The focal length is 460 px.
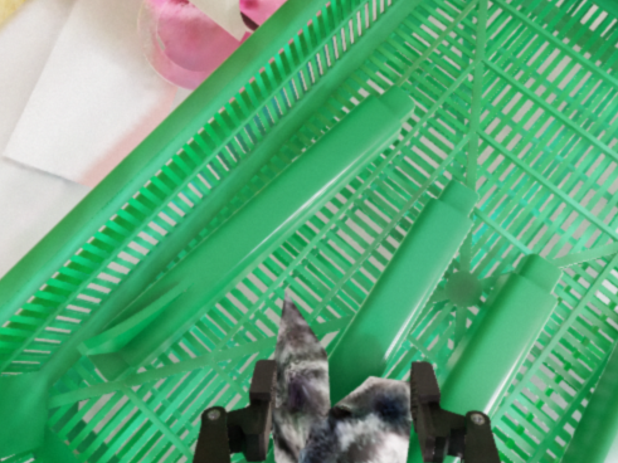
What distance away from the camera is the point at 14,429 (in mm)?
203

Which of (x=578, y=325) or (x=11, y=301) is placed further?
(x=578, y=325)

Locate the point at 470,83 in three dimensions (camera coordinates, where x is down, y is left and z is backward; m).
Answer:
(-0.080, -0.087, -0.244)

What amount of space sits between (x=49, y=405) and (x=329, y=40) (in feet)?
0.713

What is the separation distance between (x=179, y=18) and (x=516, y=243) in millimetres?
221

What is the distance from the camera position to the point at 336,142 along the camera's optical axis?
0.215 meters

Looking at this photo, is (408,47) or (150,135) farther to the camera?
(408,47)

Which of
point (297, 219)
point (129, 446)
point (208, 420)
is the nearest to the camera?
point (208, 420)

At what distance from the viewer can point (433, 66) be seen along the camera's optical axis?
277 millimetres

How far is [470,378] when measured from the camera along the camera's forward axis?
191 millimetres

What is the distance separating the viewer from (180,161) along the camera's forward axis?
0.654 ft

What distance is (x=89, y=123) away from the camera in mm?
281

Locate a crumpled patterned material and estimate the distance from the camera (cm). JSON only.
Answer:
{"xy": [371, 415], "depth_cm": 17.2}

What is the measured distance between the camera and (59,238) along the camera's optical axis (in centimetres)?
18.0

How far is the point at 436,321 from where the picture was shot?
220mm

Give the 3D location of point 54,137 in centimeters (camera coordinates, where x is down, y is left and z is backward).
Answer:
(-5.6, 15.1, -28.0)

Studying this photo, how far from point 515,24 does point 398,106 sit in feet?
0.309

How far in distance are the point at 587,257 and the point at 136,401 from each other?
22.5 centimetres
